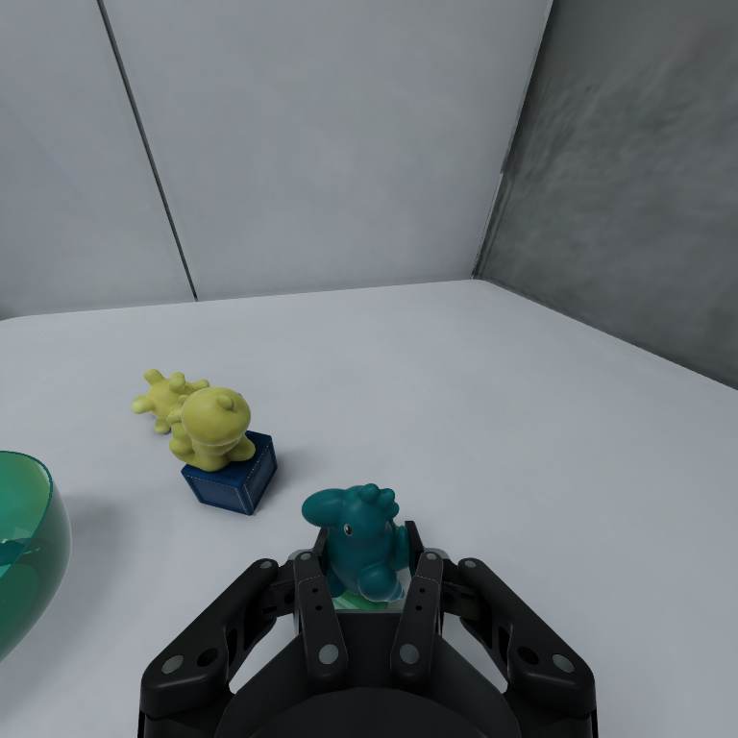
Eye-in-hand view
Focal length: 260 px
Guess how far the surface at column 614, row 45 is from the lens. 554 mm.
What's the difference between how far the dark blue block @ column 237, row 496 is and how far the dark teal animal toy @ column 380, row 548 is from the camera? 75 mm.
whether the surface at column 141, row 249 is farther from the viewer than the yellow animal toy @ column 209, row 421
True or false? True.
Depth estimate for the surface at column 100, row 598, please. 189 mm.
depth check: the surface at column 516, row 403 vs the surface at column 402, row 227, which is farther The surface at column 402, row 227.
